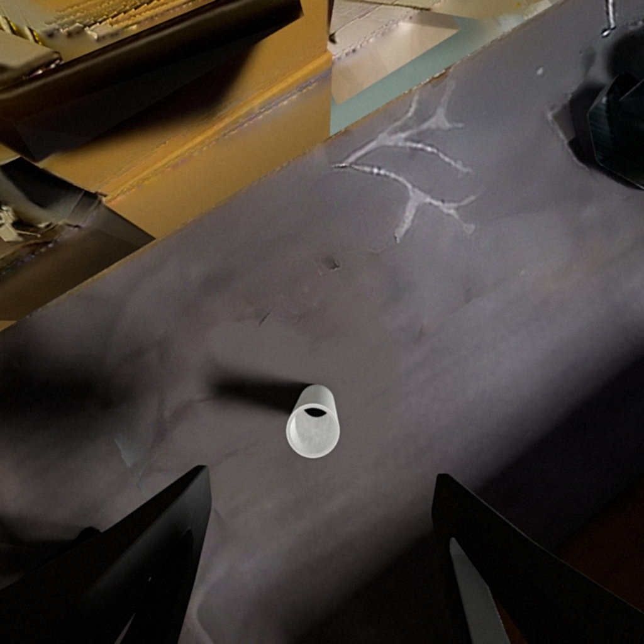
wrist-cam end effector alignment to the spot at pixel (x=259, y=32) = 2.7 in left, then 8.0 in up
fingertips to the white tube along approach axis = 4.1 in
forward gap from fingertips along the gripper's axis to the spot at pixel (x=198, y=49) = 13.5 in
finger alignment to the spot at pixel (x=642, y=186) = 10.2 in right, then 2.6 in up
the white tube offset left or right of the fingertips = 0.3 in left
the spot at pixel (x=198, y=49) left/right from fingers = 4.7 in left
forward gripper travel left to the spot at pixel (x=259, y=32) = 14.8 in
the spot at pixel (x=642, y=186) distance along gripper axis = 10.5 in
